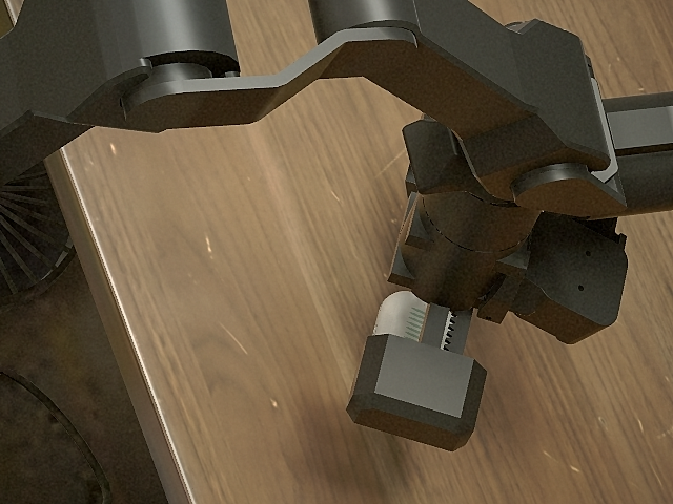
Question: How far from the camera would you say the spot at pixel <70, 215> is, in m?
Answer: 1.41 m

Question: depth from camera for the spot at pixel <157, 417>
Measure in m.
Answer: 1.38 m

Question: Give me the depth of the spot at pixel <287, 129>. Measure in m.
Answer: 1.47 m

